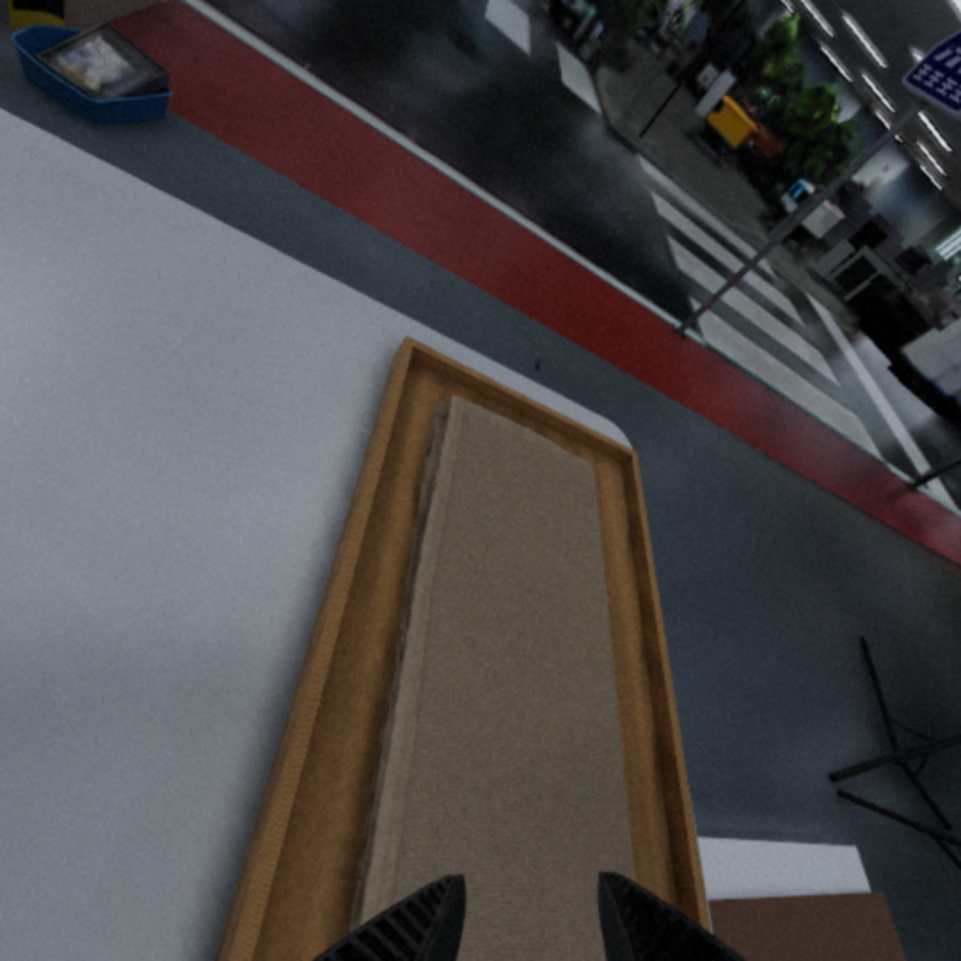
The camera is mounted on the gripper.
The wooden tray wall at (322, 652): offset from the fingertips, in the hand frame? (in centimeters) -> 11 to the left, then 1 up, then 14 forward
How far ahead of your fingertips is the spot at pixel (111, 935), counting only the way the gripper faces? (in centimeters) Leave out the unit. -> 7
What distance along the pointing axis separates the jaws from the spot at pixel (63, 917)? (in centimeters) Leave out the unit. -> 6
Looking at the gripper, is the spot at pixel (111, 935) off to its left or its right? -> left
To get my fingers lined up with the spot at pixel (63, 917), which way and how far do I move sideways? (in centimeters) -> 17 to the left
